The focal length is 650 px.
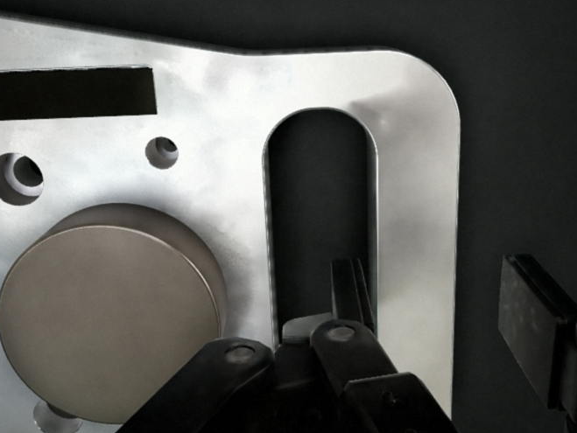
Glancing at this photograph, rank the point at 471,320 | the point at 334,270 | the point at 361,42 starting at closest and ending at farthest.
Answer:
the point at 334,270, the point at 361,42, the point at 471,320

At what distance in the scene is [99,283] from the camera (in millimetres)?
156

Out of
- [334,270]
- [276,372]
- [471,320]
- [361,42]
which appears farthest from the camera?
[471,320]

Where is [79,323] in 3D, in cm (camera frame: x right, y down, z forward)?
(-5.1, 2.6, 15.9)

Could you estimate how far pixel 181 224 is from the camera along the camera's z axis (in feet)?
0.555

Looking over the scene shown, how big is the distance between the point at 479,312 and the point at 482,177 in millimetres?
43

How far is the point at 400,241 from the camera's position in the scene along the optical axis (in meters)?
0.171

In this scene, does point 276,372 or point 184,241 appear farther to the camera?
point 184,241

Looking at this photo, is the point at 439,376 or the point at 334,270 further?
the point at 439,376

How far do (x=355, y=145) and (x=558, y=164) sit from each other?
58mm

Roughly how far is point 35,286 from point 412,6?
0.391ft

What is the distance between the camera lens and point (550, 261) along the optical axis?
0.638 feet

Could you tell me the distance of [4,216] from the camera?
171mm

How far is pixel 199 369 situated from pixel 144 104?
76 mm

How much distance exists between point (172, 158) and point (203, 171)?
0.016 m

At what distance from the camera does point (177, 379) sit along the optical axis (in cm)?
10.8

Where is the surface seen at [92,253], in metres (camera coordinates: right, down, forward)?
(-0.046, 0.009, 0.154)

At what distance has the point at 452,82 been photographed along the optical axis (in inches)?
7.05

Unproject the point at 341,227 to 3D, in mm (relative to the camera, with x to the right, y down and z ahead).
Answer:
(15, 3, 192)

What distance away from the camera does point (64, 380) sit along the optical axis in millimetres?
164

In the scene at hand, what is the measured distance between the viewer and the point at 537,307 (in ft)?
0.454

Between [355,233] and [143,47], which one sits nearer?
[143,47]

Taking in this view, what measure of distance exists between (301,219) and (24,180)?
0.254ft
